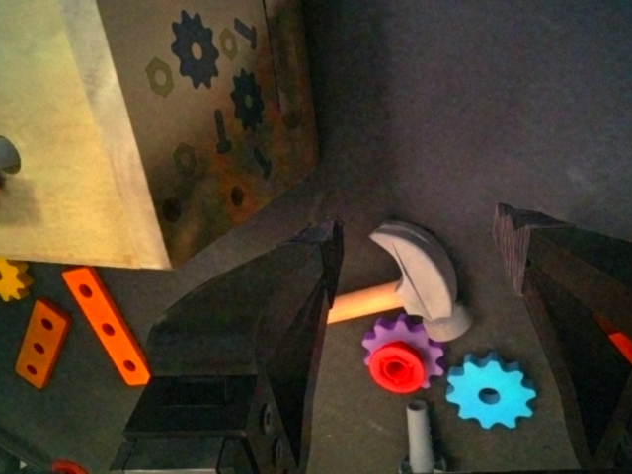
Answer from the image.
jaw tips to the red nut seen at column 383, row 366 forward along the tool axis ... 4.2 cm.
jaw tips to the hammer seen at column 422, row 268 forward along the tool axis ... 4.9 cm.
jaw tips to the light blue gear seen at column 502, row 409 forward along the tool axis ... 3.0 cm.
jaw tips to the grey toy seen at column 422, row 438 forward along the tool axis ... 2.7 cm.
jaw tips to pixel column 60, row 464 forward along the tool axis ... 1.3 cm.
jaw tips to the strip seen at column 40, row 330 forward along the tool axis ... 12.4 cm.
